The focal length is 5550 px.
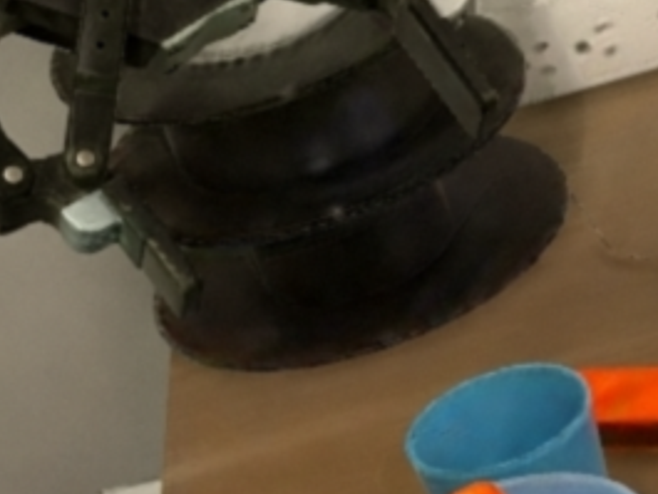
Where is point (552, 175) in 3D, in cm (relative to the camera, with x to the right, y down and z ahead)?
(10.3, -3.3, 255.1)

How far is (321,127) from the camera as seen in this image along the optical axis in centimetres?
244.6

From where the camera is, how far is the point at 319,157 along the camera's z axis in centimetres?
245.2

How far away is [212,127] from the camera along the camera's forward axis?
8.061 ft

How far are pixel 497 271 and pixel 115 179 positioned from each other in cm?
107.3

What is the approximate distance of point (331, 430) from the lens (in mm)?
2415

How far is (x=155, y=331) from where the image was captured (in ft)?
9.176

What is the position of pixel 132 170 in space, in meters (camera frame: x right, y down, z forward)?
(-0.089, -0.035, 2.528)

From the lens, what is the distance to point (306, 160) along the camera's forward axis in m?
2.452

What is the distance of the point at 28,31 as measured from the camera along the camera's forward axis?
1453 millimetres

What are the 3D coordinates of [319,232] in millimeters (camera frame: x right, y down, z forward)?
(-4, -7, 2489)

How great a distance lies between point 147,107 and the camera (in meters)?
2.428

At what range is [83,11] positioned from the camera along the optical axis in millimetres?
1432
